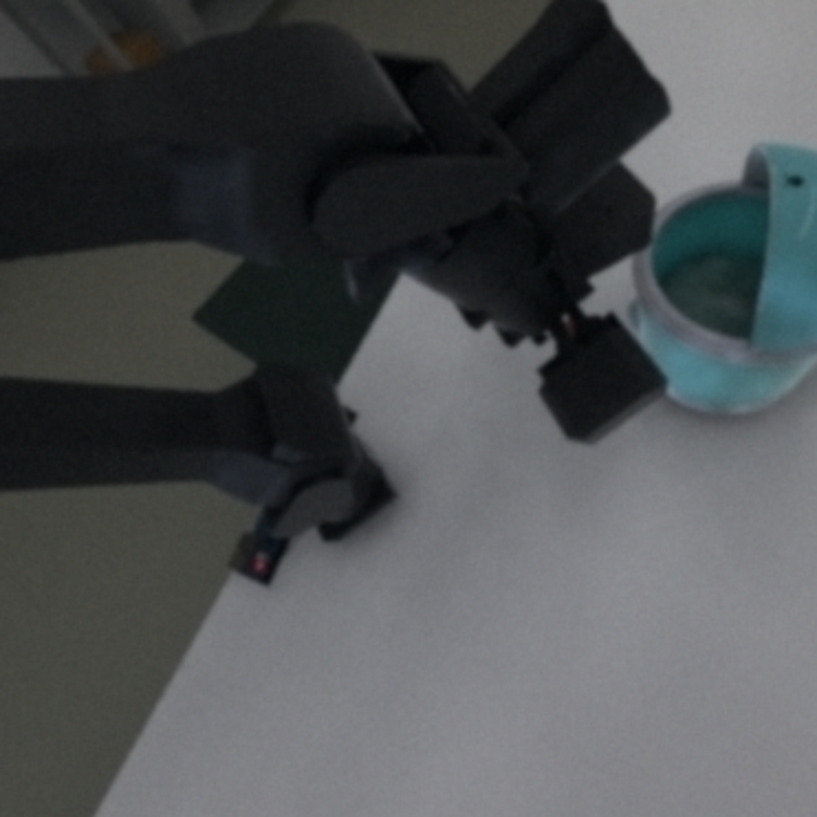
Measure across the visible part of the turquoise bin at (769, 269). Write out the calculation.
Physical span ≈ 14.6 cm
Opposite edges: (720, 183), (805, 374)
Apparent span = √((805 - 720)² + (374 - 183)²) = 209 px
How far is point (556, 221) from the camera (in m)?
0.275
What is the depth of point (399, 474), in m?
0.446
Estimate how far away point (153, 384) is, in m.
1.485
